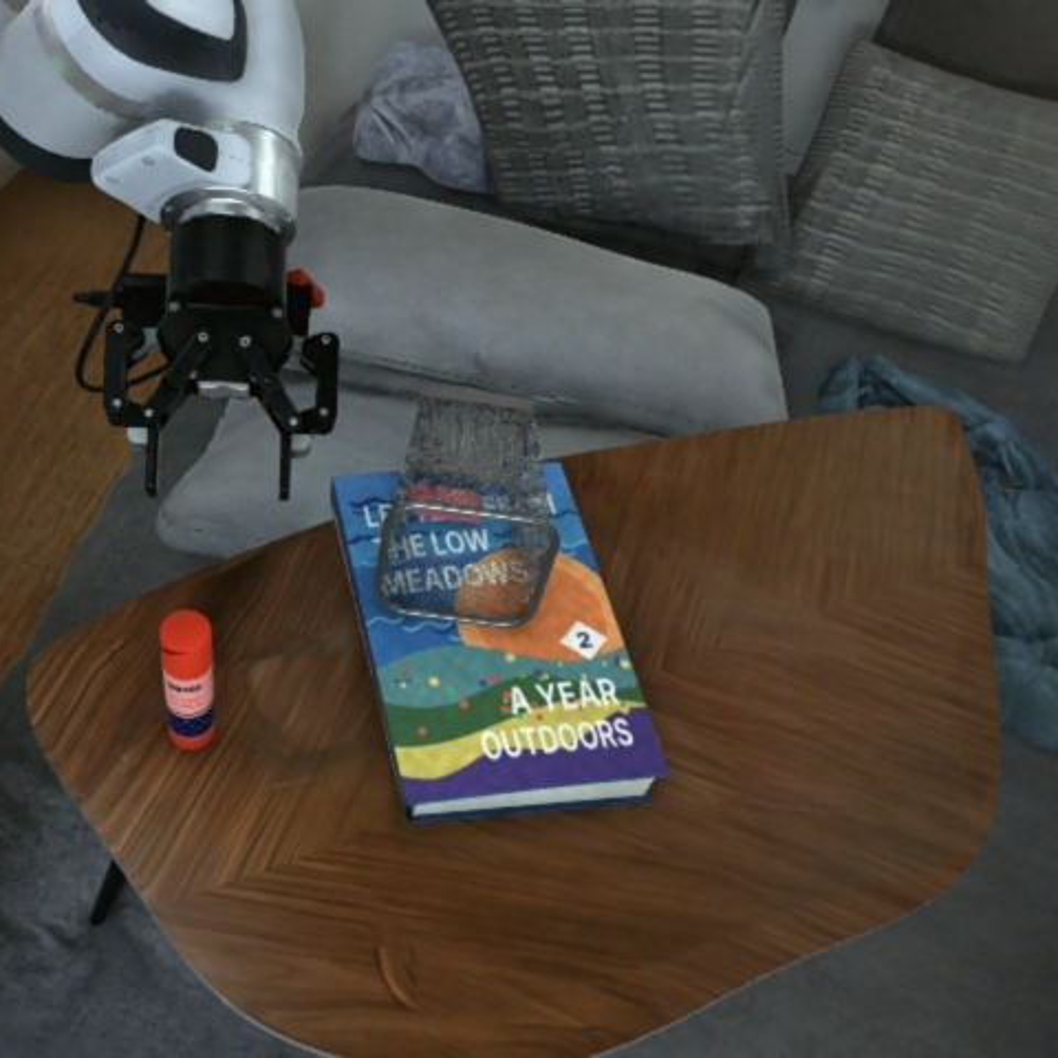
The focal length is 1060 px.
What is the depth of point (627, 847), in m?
0.631
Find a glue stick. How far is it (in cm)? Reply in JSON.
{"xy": [188, 704], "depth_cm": 59.7}
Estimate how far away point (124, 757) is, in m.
0.630
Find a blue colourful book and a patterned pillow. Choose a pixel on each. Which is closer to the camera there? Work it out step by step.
Blue colourful book: at (545, 682), depth ~ 65.1 cm
Patterned pillow: at (1006, 195), depth ~ 171.6 cm
Comparison: 65.1 < 171.6
Closer: blue colourful book
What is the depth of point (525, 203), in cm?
185.4
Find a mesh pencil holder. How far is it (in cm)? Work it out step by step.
Location: (503, 419)
Opposite edges: (458, 621), (490, 394)
Apparent size = sqrt((490 - 458)**2 + (621 - 394)**2) = 229 px
True size ~ 14.7 cm
Distance from the camera = focal length * true size / apparent size = 1060 * 14.7 / 229 = 68.0 cm
